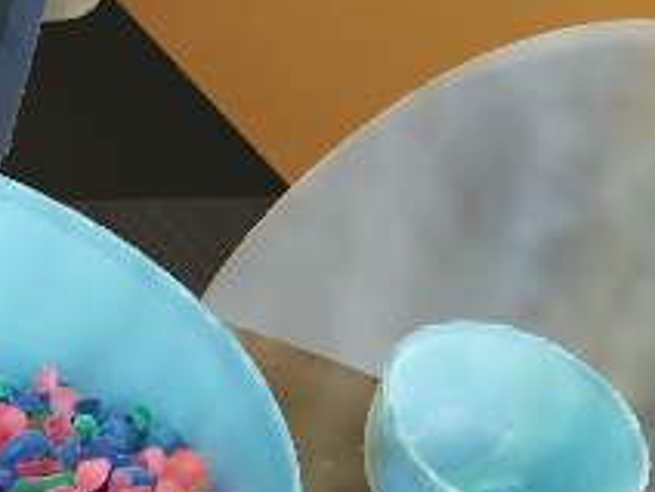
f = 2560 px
**Between the spot at (585,202) and the blue measuring spoon at (539,484), which is at greater depth?**
The spot at (585,202)

**For the log: distance between the blue measuring spoon at (539,484) and the spot at (489,63)? (Unit: cm) No need to be exact. Say it as you would aloud.**
One hundred two centimetres

**Is the spot at (489,63) or is the spot at (112,246) the farther one from the camera?**
The spot at (489,63)

**The spot at (480,292) to the spot at (638,468), how far? (Unit: cm) No need to be exact. Say it as you would aloud.**
One hundred seven centimetres

